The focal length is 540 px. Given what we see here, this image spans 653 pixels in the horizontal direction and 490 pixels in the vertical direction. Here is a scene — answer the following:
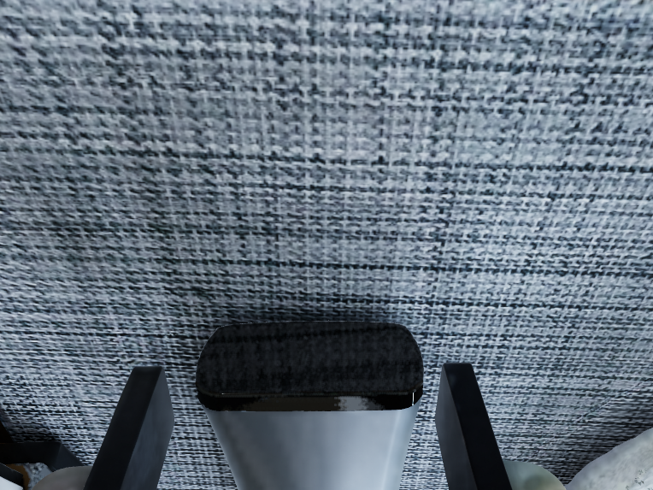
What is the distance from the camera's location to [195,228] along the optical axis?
0.405 ft

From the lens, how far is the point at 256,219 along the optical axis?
0.398ft

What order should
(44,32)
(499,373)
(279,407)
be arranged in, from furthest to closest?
1. (499,373)
2. (279,407)
3. (44,32)

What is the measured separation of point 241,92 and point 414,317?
7.3 centimetres

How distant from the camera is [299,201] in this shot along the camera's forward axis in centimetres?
11.8

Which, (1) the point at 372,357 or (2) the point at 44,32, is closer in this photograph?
(2) the point at 44,32

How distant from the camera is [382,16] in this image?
93mm

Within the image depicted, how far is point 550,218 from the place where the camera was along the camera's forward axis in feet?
0.395

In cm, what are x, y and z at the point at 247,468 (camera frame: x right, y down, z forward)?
(-2.0, 5.6, 13.7)

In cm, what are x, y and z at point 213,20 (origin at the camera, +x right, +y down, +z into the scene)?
(-2.0, -3.9, 9.4)

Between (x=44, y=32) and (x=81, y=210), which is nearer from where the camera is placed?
(x=44, y=32)

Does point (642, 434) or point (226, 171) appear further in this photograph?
point (642, 434)

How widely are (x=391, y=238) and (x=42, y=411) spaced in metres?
0.124

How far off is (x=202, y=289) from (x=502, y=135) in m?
0.079

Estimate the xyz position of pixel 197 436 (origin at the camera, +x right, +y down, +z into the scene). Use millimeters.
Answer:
(-42, 62, 176)

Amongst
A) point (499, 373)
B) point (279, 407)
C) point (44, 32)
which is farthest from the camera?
point (499, 373)

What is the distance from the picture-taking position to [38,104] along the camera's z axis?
0.104 metres

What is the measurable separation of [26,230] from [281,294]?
0.061m

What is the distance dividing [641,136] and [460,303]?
0.055 m

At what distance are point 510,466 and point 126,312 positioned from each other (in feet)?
0.323

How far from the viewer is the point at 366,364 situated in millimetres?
122

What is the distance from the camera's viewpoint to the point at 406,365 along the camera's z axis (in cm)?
12.2

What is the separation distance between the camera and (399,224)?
0.122 m
